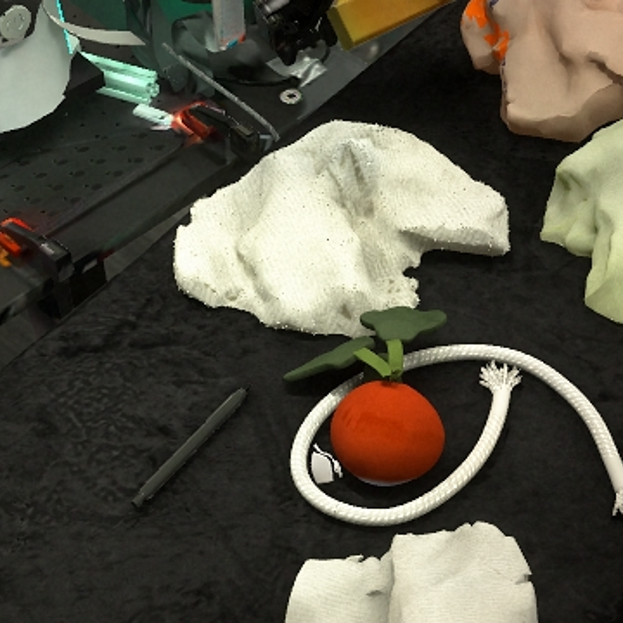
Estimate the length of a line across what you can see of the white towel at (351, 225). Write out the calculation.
Physical size: about 23.3 cm
Edge pixels: (222, 306), (453, 162)
Size in the image = sqrt((453 - 222)^2 + (306 - 162)^2) = 272 px
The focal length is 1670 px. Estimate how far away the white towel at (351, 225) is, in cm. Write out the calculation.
Distance from the camera = focal length * physical size / size in the image = 1670 * 23.3 / 272 = 143.1 cm
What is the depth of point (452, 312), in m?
1.355
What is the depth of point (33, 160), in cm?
159.8
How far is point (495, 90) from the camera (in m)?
1.537
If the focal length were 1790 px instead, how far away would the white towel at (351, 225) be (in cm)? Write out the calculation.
Distance from the camera = focal length * physical size / size in the image = 1790 * 23.3 / 272 = 153.3 cm
